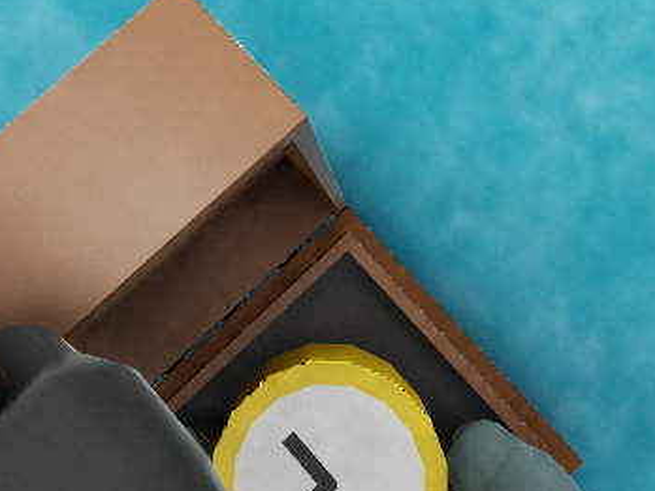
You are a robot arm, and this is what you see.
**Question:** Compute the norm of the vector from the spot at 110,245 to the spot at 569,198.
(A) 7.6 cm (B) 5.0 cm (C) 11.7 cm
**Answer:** C

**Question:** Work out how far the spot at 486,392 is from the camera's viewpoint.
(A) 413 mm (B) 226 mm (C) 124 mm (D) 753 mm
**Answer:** C

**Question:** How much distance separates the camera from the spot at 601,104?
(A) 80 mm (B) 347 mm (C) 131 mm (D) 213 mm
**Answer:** C

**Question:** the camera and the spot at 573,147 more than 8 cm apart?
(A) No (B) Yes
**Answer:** B

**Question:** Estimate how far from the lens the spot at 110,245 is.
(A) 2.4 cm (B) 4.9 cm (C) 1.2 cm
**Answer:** B

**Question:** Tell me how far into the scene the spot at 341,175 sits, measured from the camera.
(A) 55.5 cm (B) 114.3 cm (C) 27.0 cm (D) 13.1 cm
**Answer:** D

